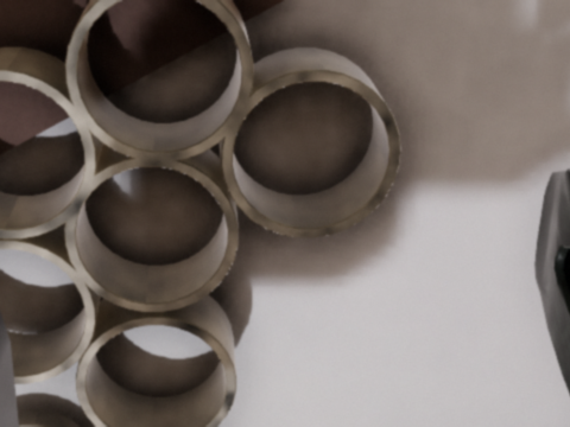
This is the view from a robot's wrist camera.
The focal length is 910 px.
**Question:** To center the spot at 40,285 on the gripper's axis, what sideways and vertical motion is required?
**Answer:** Left: 2.4 cm, then down: 2.6 cm.

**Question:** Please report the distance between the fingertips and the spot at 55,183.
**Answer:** 4.4 cm.

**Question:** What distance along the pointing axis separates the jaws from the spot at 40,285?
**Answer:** 3.9 cm.

